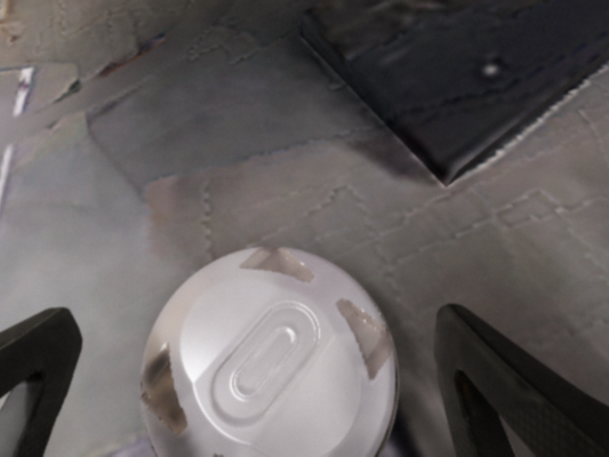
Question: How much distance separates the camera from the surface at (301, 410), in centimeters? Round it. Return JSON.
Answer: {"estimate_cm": 10}

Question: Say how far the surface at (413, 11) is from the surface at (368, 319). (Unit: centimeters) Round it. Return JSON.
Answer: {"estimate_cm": 20}

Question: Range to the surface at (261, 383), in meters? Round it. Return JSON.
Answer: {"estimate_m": 0.10}

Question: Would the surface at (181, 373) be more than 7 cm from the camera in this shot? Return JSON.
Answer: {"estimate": true}

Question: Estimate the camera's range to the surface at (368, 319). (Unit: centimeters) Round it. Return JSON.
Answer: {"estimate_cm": 11}

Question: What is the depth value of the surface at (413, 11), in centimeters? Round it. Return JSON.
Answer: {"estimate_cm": 22}

